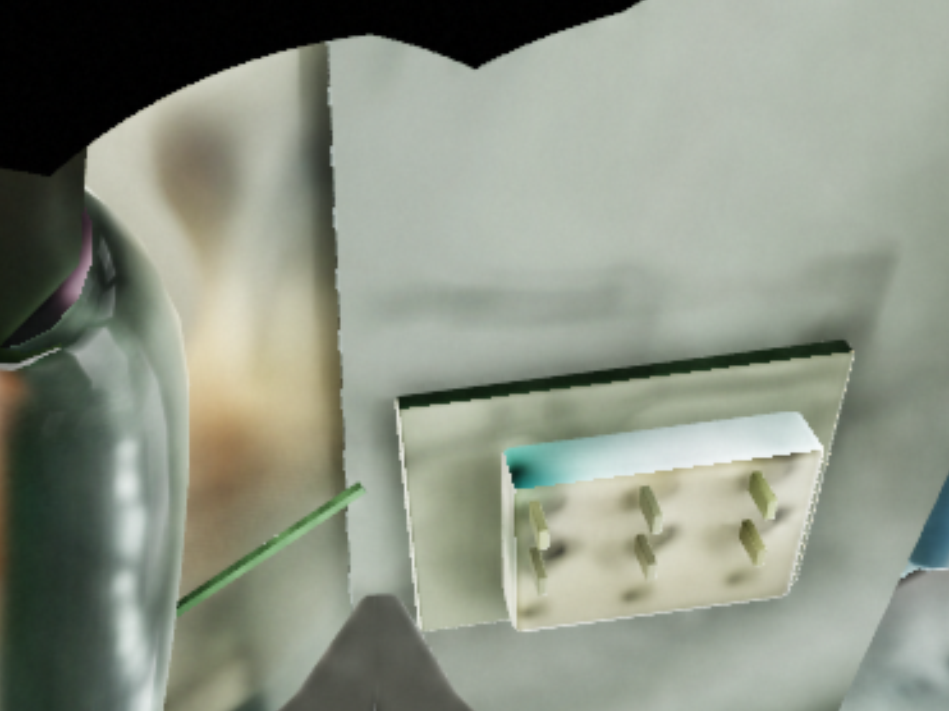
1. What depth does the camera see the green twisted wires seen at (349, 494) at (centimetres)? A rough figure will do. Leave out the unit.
15
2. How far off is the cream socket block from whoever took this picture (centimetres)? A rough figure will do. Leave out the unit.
16
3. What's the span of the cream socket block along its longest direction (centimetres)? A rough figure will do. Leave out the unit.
7
